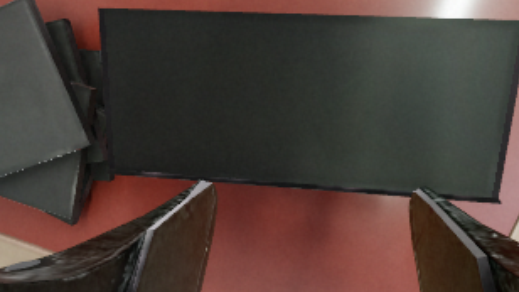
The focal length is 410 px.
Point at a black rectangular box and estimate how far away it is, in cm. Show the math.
Pixel: (428, 97)
Edges: (104, 92), (513, 112)
Size in the image = √((513 - 104)² + (112 - 92)²) = 409 px
True size ≈ 17.6 cm
Distance = focal length × true size / size in the image = 410 × 17.6 / 409 = 17.6 cm
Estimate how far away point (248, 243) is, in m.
0.295
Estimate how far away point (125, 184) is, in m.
0.296
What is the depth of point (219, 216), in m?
0.293
